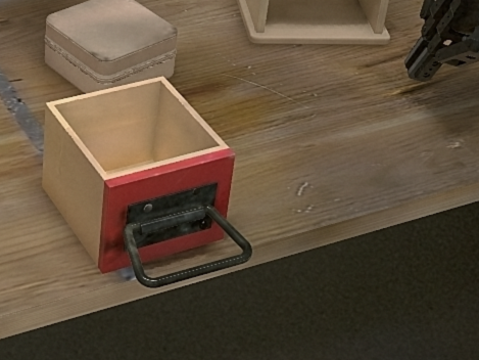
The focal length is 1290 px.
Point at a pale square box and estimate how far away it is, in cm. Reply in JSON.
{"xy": [123, 42], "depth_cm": 123.9}
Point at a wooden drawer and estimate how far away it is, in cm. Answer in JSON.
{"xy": [125, 214], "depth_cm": 101.1}
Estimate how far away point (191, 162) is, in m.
1.020
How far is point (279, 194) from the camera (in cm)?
113.3
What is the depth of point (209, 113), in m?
1.235
